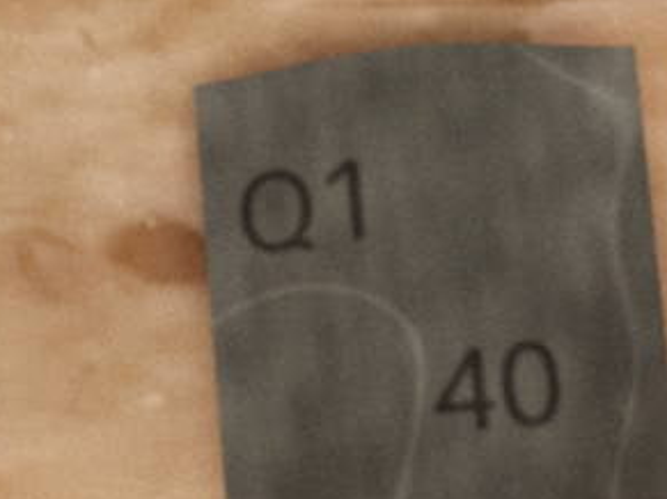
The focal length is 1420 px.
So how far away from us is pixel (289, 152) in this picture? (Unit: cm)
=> about 20.5 centimeters
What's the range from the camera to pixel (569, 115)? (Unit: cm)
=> about 20.6 centimeters
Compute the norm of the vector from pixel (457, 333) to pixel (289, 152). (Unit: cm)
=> about 3.6 centimeters
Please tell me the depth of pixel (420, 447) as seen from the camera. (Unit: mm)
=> about 195 millimeters
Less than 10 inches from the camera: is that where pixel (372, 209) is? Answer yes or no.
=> yes
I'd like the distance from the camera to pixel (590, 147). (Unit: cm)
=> about 20.7 centimeters
